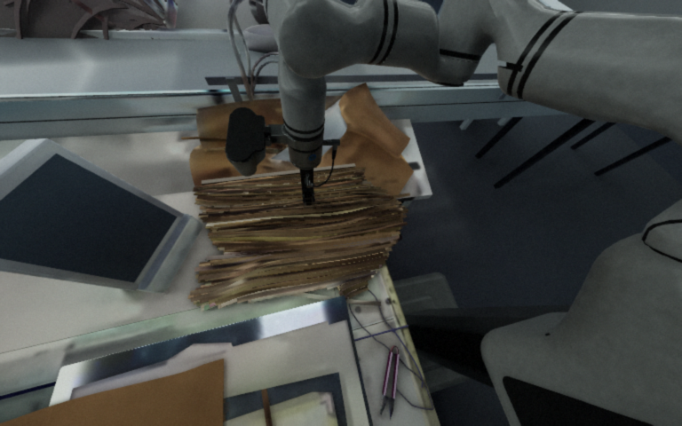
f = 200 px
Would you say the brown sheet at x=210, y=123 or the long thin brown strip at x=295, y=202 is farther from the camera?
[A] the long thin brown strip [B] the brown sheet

B

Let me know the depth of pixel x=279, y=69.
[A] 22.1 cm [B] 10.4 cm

A

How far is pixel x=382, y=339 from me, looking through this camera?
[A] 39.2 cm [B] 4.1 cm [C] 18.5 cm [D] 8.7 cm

A

